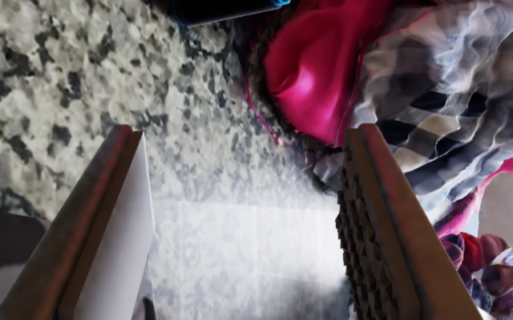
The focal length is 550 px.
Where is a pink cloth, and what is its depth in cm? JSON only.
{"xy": [311, 86], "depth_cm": 30.8}
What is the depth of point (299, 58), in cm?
30.9
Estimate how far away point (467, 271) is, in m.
0.471
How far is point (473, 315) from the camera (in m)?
0.065
